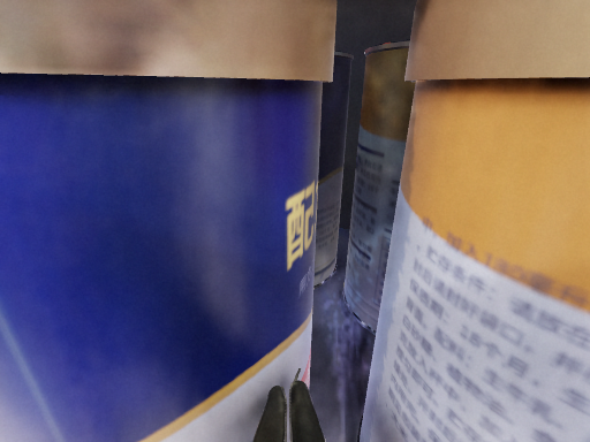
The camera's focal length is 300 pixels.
Does the camera see the point at <128, 279> from a shorter distance than the point at <290, 245>? Answer yes or no.
Answer: Yes.
Of the two, the point at <347, 150> and the point at <297, 121>, which one is farther back?
Answer: point at <347, 150>
i need the depth for the point at <157, 378>
(in centimeters) Just the number.
Answer: 6.4
